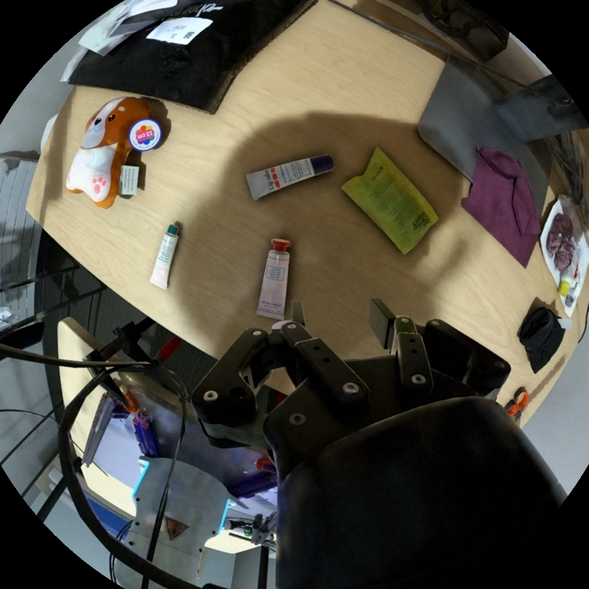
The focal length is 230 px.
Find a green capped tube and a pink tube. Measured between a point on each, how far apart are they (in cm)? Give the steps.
Green capped tube: pixel (164, 260), depth ≈ 21.9 cm
Pink tube: pixel (274, 267), depth ≈ 21.6 cm
Offset across the image ≈ 12.0 cm
Depth offset = 21.9 − 21.6 = 0.3 cm
Total distance = √(offset across the image² + depth offset²) = √(12.0² + 0.3²) = 12.0 cm
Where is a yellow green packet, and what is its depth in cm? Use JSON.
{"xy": [408, 224], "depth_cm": 20.4}
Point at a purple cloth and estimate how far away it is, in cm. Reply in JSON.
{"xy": [490, 191], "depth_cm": 19.4}
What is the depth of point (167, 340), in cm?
110.0
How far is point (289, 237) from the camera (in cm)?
22.5
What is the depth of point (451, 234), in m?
0.222
